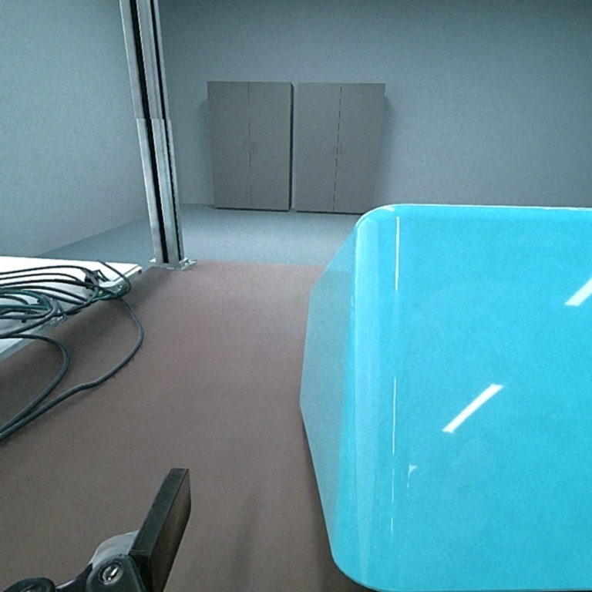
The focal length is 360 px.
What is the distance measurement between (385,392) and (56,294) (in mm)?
625

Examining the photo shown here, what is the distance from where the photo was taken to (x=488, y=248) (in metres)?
0.103

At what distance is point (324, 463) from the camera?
0.431ft

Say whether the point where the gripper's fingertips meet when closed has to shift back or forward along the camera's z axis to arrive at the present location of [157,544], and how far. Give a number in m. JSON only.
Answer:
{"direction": "back", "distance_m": 0.046}

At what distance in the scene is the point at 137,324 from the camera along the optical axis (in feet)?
1.463

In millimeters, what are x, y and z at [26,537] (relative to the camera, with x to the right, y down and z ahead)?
(-157, 141, 208)

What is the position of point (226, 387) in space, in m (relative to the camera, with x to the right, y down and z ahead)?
(-0.067, 0.087, 0.341)

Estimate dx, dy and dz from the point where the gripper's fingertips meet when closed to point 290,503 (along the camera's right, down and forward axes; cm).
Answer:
(-0.5, 6.1, 7.9)

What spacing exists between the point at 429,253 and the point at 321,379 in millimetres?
87

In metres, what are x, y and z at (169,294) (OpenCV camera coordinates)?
(-0.195, -0.002, 0.547)

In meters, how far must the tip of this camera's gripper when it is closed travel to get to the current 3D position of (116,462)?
0.175

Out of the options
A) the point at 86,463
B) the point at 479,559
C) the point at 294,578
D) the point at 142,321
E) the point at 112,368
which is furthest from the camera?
the point at 142,321

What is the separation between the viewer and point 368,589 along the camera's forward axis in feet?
0.616

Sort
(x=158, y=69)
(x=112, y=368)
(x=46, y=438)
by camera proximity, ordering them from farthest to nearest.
(x=158, y=69)
(x=112, y=368)
(x=46, y=438)

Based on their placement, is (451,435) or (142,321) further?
(142,321)

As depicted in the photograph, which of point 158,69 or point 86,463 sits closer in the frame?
point 86,463

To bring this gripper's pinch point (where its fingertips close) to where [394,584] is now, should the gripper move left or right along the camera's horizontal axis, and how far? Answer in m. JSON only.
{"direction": "right", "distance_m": 0.022}

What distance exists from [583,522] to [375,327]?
71 mm

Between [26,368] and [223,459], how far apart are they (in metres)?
0.243

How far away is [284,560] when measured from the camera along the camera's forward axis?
0.200m

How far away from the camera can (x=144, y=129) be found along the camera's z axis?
573 millimetres

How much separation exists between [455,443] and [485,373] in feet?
0.067

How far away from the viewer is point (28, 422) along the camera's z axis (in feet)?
0.935

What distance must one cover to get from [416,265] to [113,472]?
25.7cm

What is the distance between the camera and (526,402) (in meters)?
0.095

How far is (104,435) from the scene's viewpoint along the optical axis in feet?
0.922

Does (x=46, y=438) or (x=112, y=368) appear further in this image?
(x=112, y=368)
